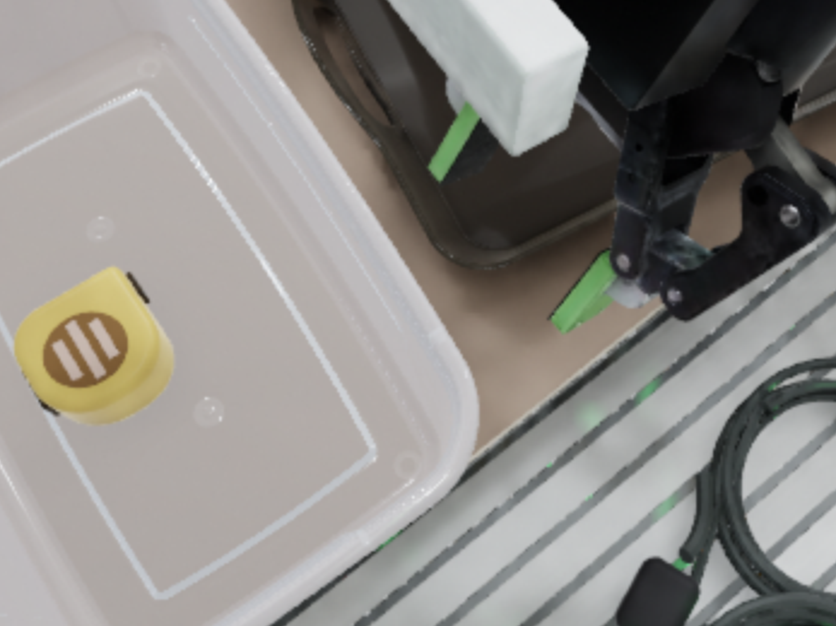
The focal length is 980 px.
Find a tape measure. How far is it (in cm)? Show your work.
Position in the image: (109, 355)
Edge pixels: (61, 293), (132, 416)
Apparent size = √((132 − 61)² + (416 − 293)²) = 142 px
Physical size ≈ 6.3 cm
Depth = focal length × physical size / apparent size = 980 × 6.3 / 142 = 43.5 cm
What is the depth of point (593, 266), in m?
0.303
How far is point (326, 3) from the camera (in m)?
0.533
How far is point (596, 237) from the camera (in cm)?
50.4
